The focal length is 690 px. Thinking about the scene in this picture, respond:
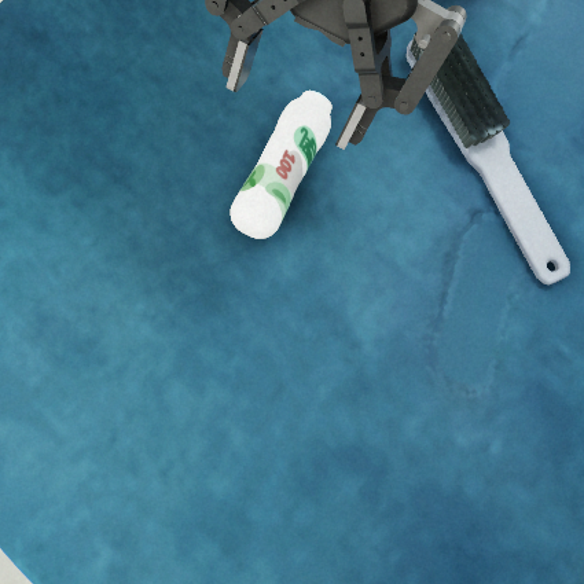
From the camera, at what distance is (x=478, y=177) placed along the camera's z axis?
517mm

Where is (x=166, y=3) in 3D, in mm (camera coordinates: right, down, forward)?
(-94, -218, 520)

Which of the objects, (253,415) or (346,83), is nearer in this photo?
(253,415)

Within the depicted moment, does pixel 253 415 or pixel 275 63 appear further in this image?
pixel 275 63

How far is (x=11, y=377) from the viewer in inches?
18.77

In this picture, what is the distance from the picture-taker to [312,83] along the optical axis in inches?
20.41

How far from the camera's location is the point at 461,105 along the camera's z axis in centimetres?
49.4

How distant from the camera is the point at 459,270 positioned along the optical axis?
0.506m

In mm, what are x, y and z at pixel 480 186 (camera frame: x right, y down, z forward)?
(141, -79, 516)

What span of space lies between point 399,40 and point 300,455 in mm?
319

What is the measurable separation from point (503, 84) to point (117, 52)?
29.3cm

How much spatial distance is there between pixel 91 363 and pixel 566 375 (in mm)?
340

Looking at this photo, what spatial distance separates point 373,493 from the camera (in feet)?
1.580

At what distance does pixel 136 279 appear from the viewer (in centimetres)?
49.1

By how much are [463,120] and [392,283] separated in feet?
0.417

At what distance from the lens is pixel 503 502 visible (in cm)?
48.6

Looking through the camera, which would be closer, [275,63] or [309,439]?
[309,439]

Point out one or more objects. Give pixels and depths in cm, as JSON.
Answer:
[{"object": "white bottle", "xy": [296, 127], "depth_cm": 47.4}]
